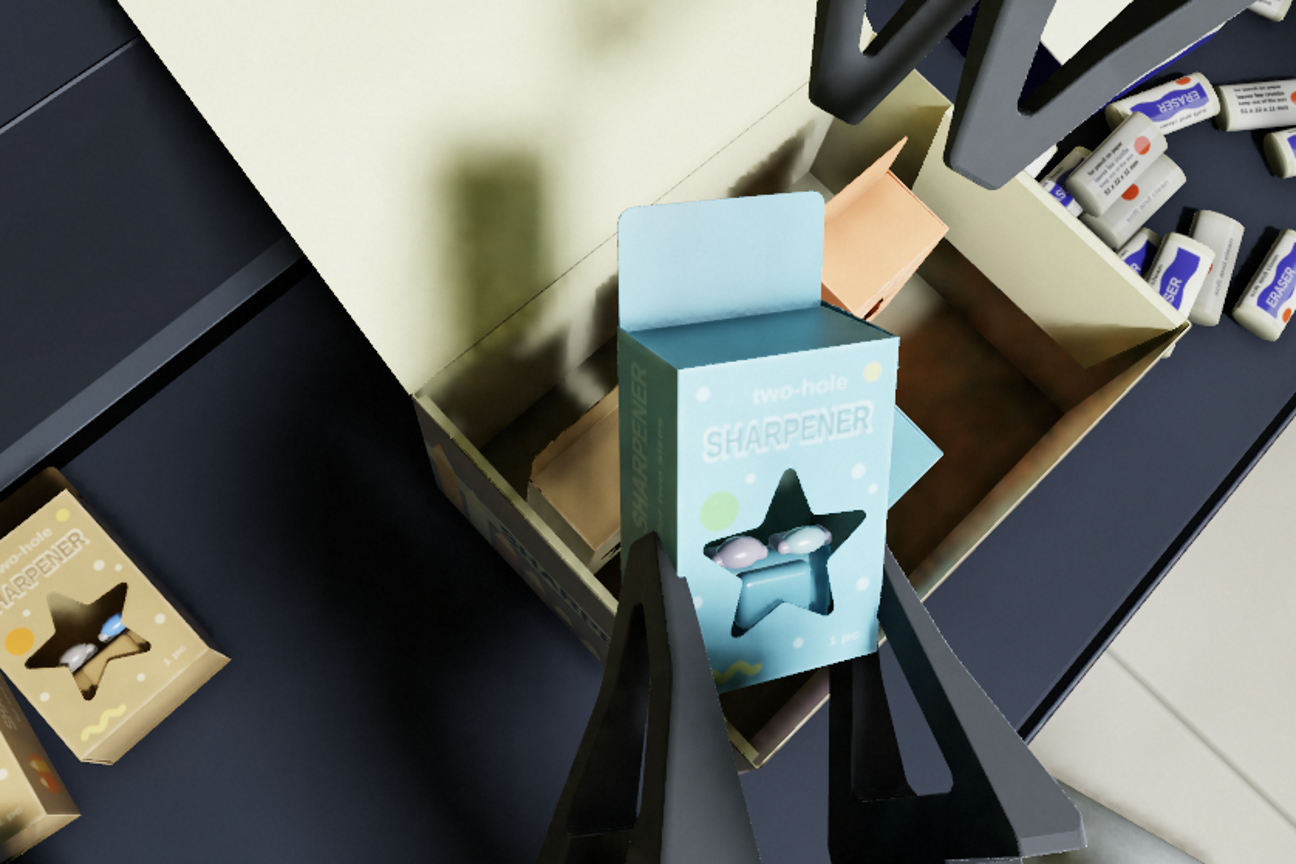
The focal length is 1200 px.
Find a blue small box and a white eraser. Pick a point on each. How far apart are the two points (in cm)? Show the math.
Blue small box: pixel (713, 455), depth ≈ 23.8 cm
White eraser: pixel (1258, 110), depth ≈ 54.5 cm
Offset in the image plane ≈ 29.5 cm
Depth offset = 54.5 - 23.8 = 30.7 cm
Straight-line distance = sqrt(offset in the image plane^2 + depth offset^2) = sqrt(29.5^2 + 30.7^2) = 42.6 cm
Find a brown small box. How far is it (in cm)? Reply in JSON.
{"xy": [105, 694], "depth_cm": 38.9}
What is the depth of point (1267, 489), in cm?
165.4
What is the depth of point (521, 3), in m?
0.356
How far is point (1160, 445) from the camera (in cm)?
49.7
